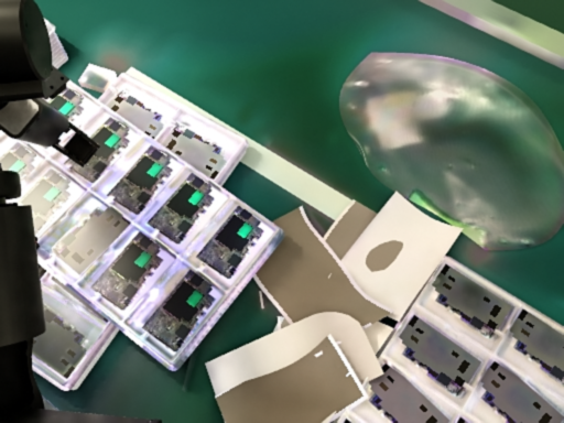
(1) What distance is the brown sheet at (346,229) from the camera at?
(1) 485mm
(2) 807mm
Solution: 2
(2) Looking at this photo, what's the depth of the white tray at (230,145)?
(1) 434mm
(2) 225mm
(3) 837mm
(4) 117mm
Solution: 3
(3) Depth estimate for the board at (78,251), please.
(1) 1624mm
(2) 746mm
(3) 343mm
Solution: 2
